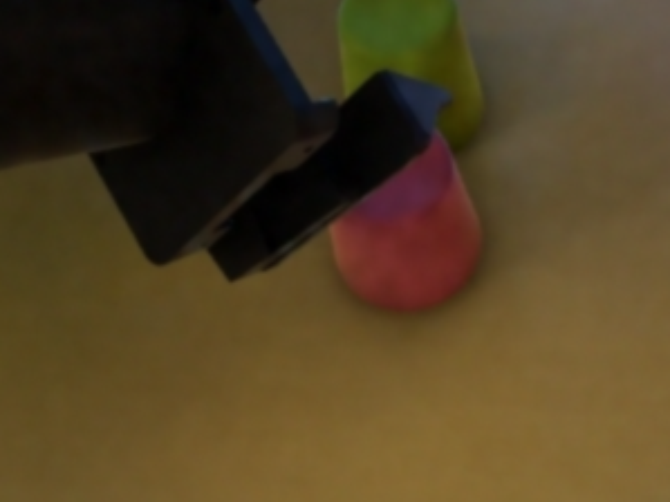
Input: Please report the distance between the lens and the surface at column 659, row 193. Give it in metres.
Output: about 0.339 m
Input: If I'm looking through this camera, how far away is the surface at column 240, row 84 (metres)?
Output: about 0.137 m
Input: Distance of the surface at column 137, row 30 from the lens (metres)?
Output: about 0.132 m
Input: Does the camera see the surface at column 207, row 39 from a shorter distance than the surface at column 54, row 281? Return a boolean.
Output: true
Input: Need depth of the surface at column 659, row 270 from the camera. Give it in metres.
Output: about 0.326 m
